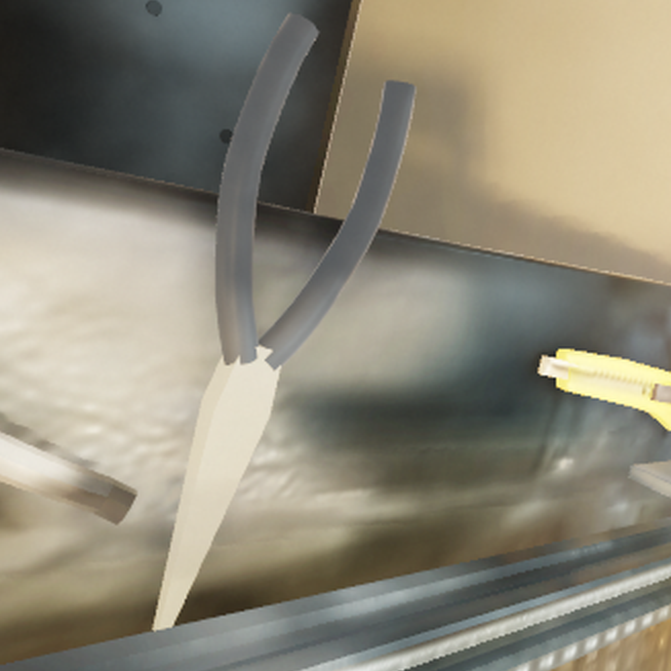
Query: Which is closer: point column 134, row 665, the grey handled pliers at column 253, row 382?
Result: Point column 134, row 665 is nearer the lens.
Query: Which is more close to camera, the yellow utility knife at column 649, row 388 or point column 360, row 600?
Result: Point column 360, row 600, I think.
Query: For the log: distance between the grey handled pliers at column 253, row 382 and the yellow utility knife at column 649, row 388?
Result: The distance is about 209 mm.
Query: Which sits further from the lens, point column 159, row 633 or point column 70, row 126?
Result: Point column 70, row 126 is farther.
